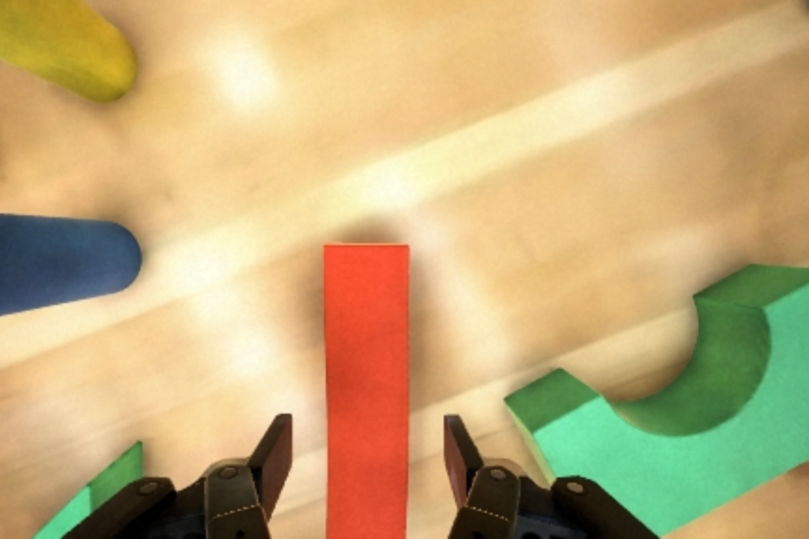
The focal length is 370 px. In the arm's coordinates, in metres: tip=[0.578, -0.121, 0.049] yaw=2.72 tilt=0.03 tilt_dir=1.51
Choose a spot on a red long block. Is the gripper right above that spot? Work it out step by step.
Red long block: pixel (377, 378)
Spot straight below the gripper: (368, 421)
Offset right in the picture ≈ 0.003 m
Offset up in the picture ≈ 0.020 m
Picture right, in the arm's axes = (cos(yaw), sin(yaw)) = (cos(2.72), sin(2.72)) = (-0.912, 0.409)
Picture up, in the arm's axes = (-sin(yaw), cos(yaw)) = (-0.409, -0.912)
Move = offset right · picture right + offset up · picture up = 0.003 · (-0.912, 0.409) + 0.020 · (-0.409, -0.912) = (-0.011, -0.017) m
Target = tip + move = (0.578, -0.121) + (-0.011, -0.017) = (0.567, -0.138) m
Distance to move = √((-0.011)² + (-0.017)²) = 0.02025 m
Lined up (within 0.02 m)? 0.02025 ≥ 0.02, so no
